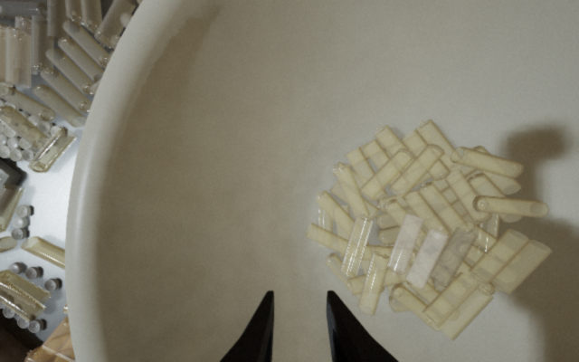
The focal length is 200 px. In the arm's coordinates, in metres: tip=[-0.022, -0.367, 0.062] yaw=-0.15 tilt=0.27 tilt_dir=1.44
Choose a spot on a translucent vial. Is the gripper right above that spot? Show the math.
Translucent vial: pixel (37, 248)
Going straight down, the gripper lands at: (295, 241)
Offset right in the image ≈ -0.255 m
Offset up in the image ≈ -0.009 m
Image right, in the arm's axes = (cos(yaw), sin(yaw)) = (cos(-0.15), sin(-0.15)) = (0.989, -0.149)
Image up, in the arm's axes = (-sin(yaw), cos(yaw)) = (0.149, 0.989)
Move = offset right · image right + offset up · image up = -0.255 · (0.989, -0.149) + (-0.009) · (0.149, 0.989) = (-0.254, 0.029) m
New position = tip + move = (-0.022, -0.367) + (-0.254, 0.029) = (-0.276, -0.338) m
Length of the move = √((-0.254)² + 0.029²) = 0.256 m
Lined up (within 0.02 m)? 0.256 ≥ 0.02, so no
